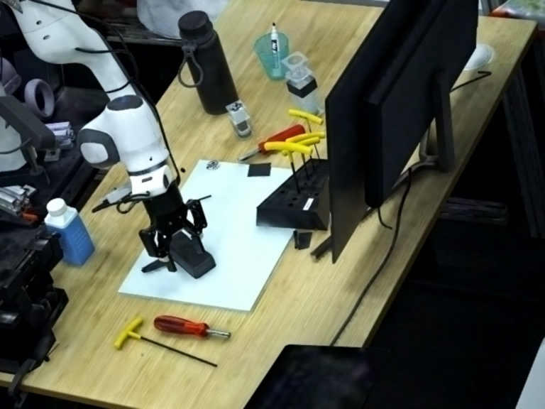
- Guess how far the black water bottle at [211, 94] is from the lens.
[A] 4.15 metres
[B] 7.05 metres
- [A] 4.15 metres
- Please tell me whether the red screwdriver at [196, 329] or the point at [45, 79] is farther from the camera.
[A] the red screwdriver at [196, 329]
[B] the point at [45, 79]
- [B] the point at [45, 79]
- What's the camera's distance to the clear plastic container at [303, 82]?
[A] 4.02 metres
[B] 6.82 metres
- [A] 4.02 metres
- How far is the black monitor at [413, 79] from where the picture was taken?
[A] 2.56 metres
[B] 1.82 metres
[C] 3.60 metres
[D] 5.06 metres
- [C] 3.60 metres
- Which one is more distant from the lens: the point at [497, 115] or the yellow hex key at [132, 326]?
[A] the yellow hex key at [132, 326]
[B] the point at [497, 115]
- [B] the point at [497, 115]
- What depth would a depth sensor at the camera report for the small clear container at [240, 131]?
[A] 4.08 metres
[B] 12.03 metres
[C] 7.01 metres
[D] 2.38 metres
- [A] 4.08 metres
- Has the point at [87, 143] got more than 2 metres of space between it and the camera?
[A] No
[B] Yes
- [B] Yes
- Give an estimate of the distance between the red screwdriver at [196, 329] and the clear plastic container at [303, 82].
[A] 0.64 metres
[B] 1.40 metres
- [A] 0.64 metres
